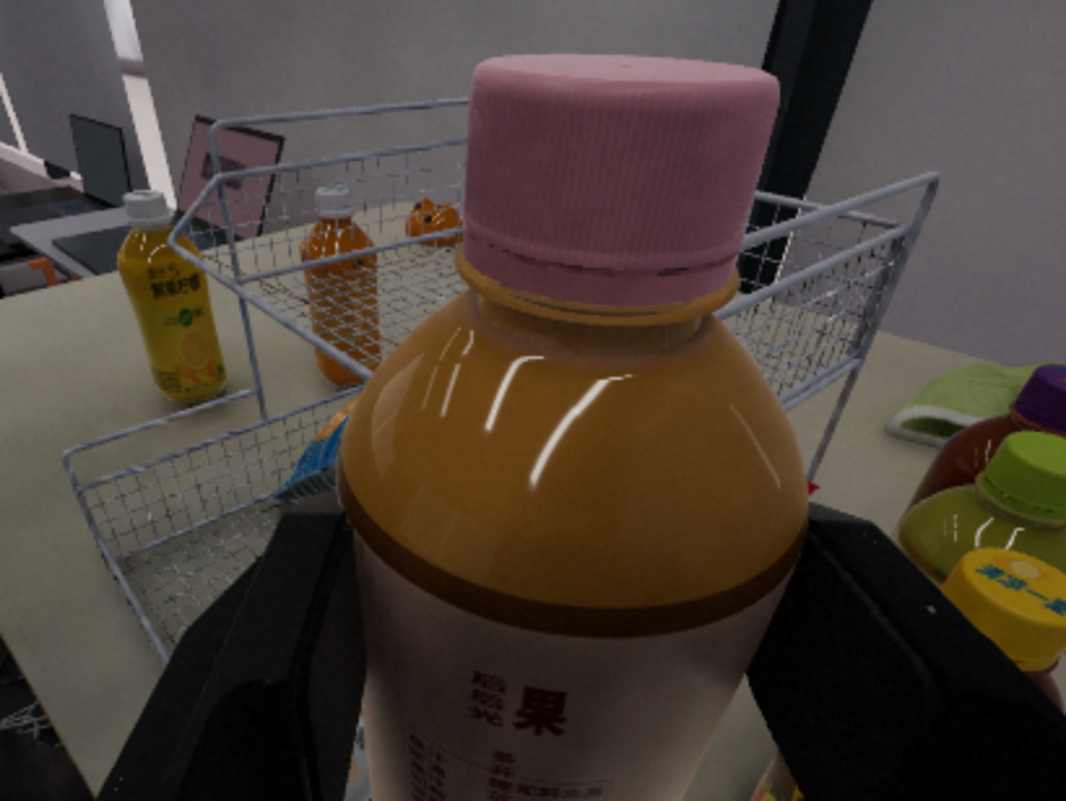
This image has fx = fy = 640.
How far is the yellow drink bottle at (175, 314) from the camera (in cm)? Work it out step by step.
Real size ~ 14.2 cm
Opposite edges: (148, 226), (202, 400)
Apparent size = sqrt((202 - 148)**2 + (400 - 226)**2) = 182 px
Depth = focal length * real size / apparent size = 640 * 14.2 / 182 = 49.9 cm
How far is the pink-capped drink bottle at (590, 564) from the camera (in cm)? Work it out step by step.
Real size ~ 4.8 cm
Opposite edges: (353, 542), (787, 583)
Apparent size = sqrt((787 - 353)**2 + (583 - 542)**2) = 436 px
Depth = focal length * real size / apparent size = 640 * 4.8 / 436 = 7.0 cm
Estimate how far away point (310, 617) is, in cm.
6.1
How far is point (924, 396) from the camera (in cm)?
52.8
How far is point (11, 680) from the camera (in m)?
1.181
